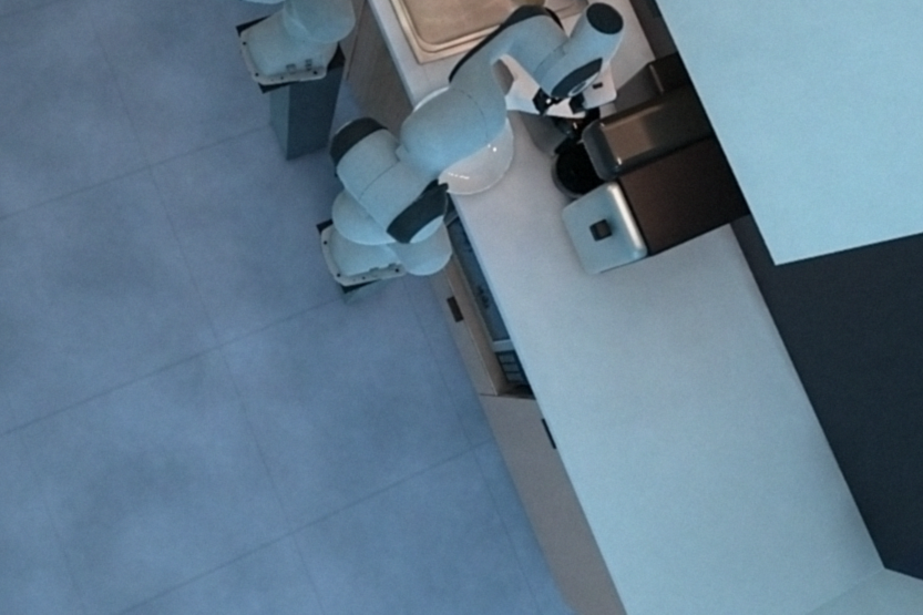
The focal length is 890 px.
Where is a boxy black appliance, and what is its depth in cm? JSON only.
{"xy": [641, 212], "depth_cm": 181.9}
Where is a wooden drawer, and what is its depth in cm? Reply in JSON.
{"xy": [478, 379], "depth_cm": 266.3}
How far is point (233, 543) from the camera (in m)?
2.639
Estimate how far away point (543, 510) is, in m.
2.493
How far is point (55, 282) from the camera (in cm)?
266.7
